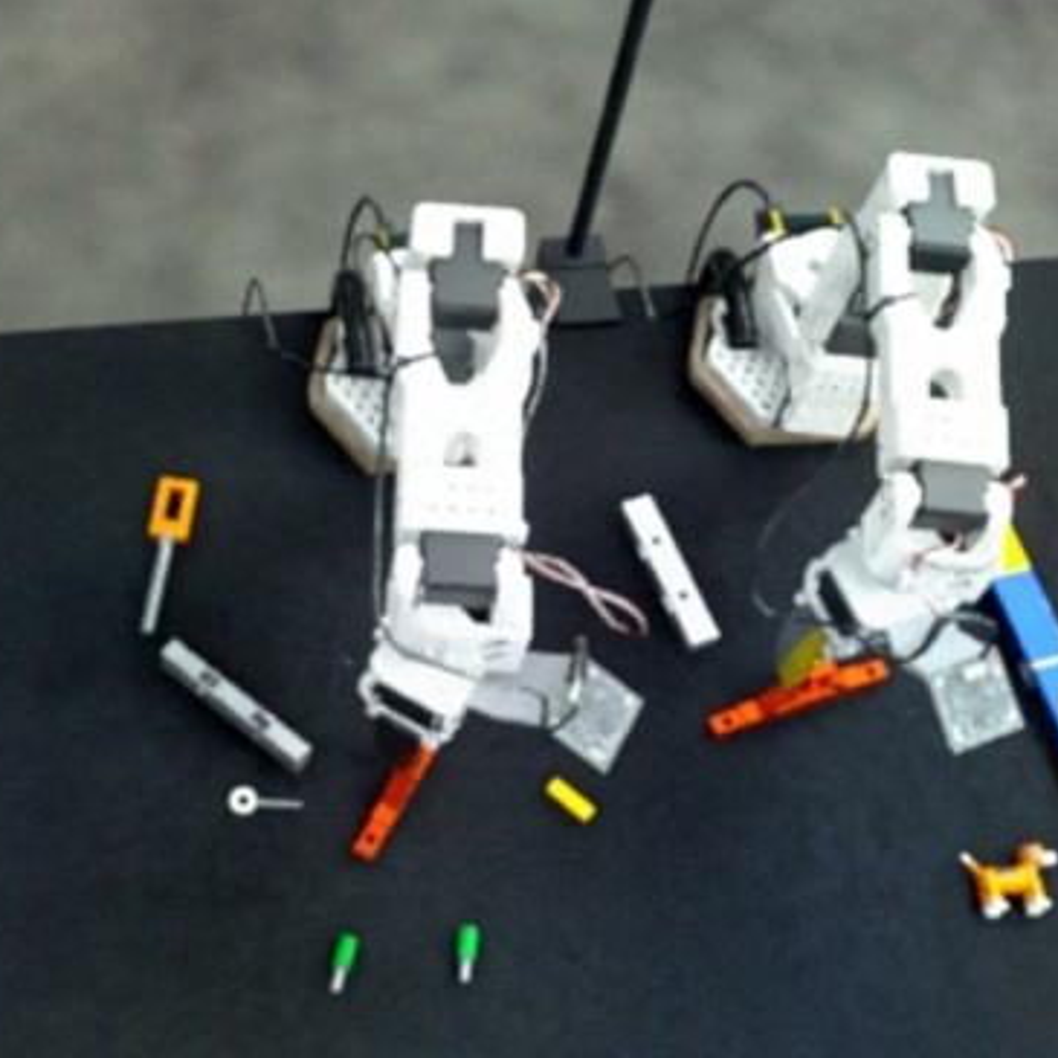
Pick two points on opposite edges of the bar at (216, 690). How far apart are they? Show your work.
Real size ≈ 9.8 cm
Edges: (164, 649), (305, 762)
Size in pixels = √((305 - 164)² + (762 - 649)²) = 181 px
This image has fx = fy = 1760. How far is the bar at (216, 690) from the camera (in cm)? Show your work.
Depth = focal length × real size / size in pixels = 1760 × 9.8 / 181 = 95.3 cm
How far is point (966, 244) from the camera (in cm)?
83.9
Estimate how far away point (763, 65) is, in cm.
227.0
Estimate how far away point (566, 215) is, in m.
2.109
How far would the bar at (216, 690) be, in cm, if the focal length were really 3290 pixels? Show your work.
Depth = focal length × real size / size in pixels = 3290 × 9.8 / 181 = 178.1 cm
